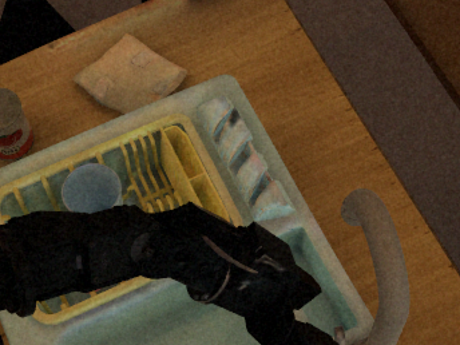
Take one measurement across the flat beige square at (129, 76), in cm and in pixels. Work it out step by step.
Actual span ≈ 7.6 cm
Endpoints: (101, 105), (154, 52)
Apparent span = √((154 − 101)² + (105 − 52)²) = 75 px
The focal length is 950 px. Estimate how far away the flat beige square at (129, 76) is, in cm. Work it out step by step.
Distance = focal length × actual span ÷ apparent span = 950 × 7.6 ÷ 75 = 96.3 cm
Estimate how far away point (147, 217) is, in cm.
55.3
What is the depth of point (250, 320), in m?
0.620
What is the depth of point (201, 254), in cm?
56.4
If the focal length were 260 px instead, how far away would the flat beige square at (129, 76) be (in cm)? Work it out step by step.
Distance = focal length × actual span ÷ apparent span = 260 × 7.6 ÷ 75 = 26.3 cm
